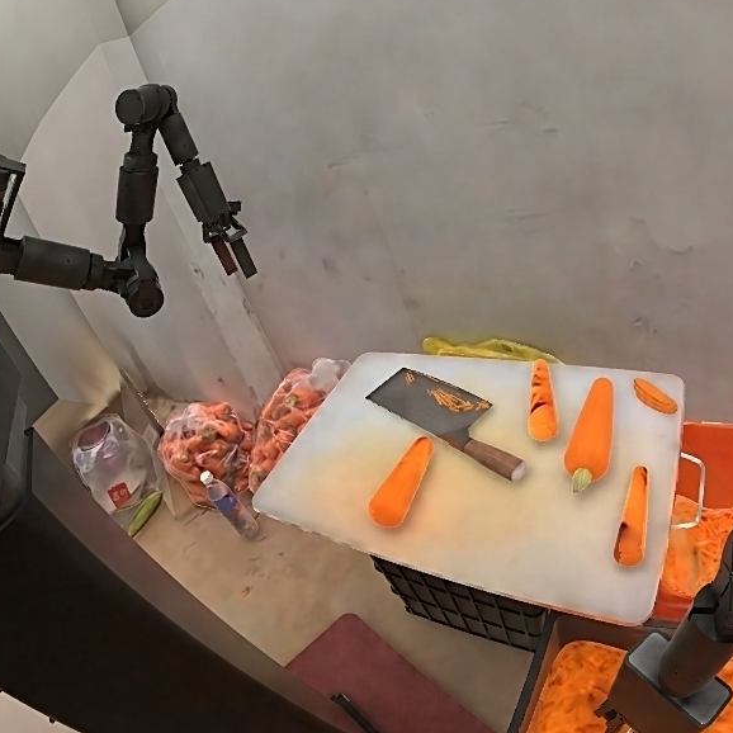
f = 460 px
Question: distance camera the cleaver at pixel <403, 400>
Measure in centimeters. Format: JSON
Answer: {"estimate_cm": 70.6}

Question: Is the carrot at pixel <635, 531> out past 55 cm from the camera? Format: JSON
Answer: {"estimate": false}

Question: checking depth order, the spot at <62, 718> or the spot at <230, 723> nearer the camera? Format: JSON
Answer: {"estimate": "spot at <62, 718>"}

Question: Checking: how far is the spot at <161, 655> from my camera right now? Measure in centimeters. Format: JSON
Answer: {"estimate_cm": 30.1}

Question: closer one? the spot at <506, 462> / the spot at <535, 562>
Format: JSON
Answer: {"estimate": "spot at <535, 562>"}

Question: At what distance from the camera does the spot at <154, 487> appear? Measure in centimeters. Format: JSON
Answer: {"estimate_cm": 151.4}

